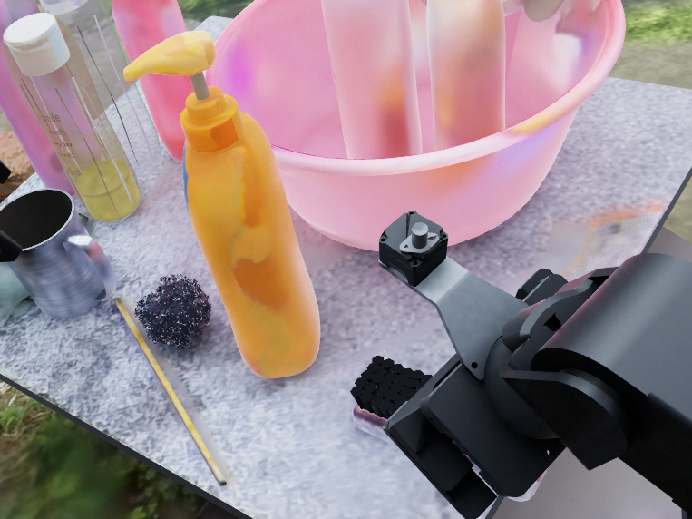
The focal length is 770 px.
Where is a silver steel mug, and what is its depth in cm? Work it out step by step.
Pixel: (80, 269)
Opposite edges: (19, 196), (86, 311)
Span in pixels = √((86 - 19)² + (311 - 196)²) = 133 px
True span ≈ 12.0 cm
Distance from the camera = focal length × true span / span in pixels = 770 × 12.0 / 133 = 69.5 cm
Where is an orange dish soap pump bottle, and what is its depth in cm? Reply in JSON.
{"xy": [234, 200], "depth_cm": 47.8}
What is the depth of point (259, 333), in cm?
56.3
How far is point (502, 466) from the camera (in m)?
0.37
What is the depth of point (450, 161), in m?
0.53
